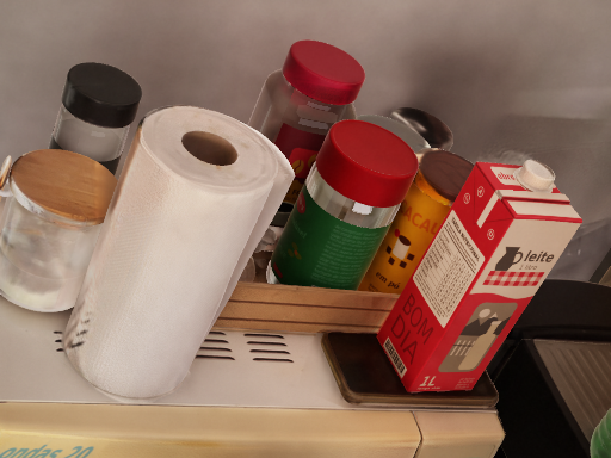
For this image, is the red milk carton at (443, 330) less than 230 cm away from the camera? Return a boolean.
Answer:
True
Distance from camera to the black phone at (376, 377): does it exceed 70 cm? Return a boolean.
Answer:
True
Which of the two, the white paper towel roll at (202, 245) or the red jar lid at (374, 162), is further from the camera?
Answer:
The red jar lid.
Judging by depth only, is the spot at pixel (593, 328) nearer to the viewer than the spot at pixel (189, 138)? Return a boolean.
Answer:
False
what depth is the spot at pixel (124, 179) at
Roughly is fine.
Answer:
Roughly 78 cm.
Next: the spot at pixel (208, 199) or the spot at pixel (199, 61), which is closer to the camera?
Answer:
The spot at pixel (208, 199).
